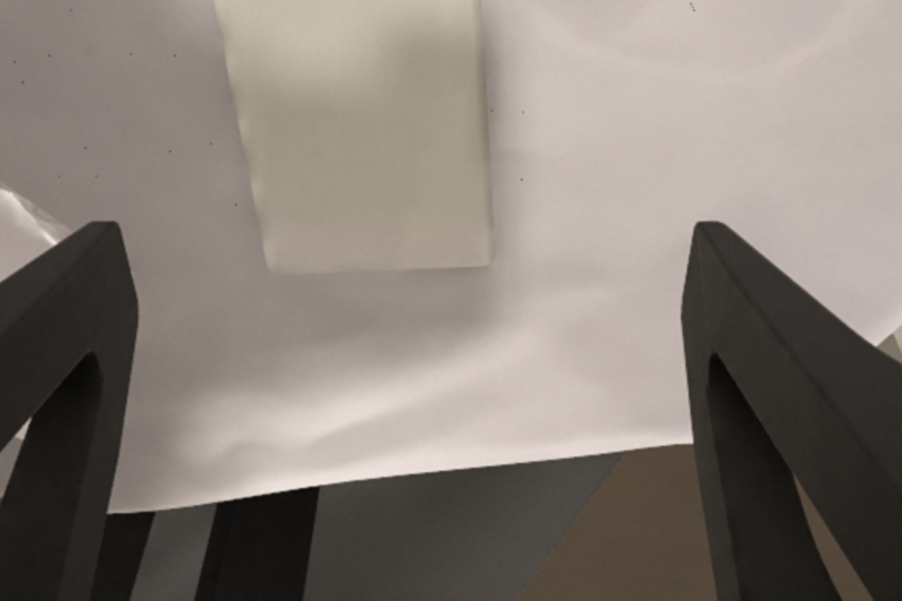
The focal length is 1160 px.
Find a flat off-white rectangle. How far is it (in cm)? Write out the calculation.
Pixel: (342, 68)
Endpoints: (226, 63), (484, 48)
Apparent span = √((484 − 226)² + (63 − 48)²) = 258 px
Actual span ≈ 4.4 cm
Distance = focal length × actual span ÷ apparent span = 1160 × 4.4 ÷ 258 = 19.8 cm
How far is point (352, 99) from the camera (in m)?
0.199
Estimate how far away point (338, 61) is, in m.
0.195
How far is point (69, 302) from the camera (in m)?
0.110
